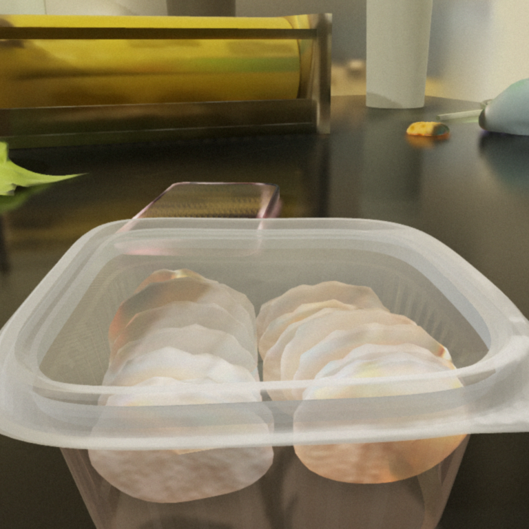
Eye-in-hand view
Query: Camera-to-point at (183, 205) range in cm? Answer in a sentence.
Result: Judging by eye, the point at (183, 205) is 45.0 cm from the camera.
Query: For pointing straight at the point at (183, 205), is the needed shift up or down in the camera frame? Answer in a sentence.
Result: As shown by the wrist cam, the gripper reaches the point at (183, 205) in aim by moving up.
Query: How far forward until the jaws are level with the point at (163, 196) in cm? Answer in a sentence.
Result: The point at (163, 196) lies ahead of the gripper tips, along the gripper axis, by 32.9 cm.
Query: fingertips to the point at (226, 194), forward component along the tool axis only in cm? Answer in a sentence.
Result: The fingertips would come level with the point at (226, 194) after a forward move of 33.6 cm.
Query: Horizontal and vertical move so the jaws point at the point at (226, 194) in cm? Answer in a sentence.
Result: For the TCP to aim directly at the point at (226, 194), the required in-plane correction is 3.9 cm to the left and 8.7 cm up.
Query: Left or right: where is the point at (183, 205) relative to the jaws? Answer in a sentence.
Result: Aligning the TCP with the point at (183, 205) requires a shift to the left.
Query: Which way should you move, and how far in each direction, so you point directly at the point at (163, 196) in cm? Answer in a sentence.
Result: In the plane normal to the approach direction, the tool must move to align with the point at (163, 196) by 8.2 cm to the left and 8.6 cm up.
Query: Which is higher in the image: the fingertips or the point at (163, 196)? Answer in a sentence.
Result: In the image, the point at (163, 196) appears higher than the fingertips.
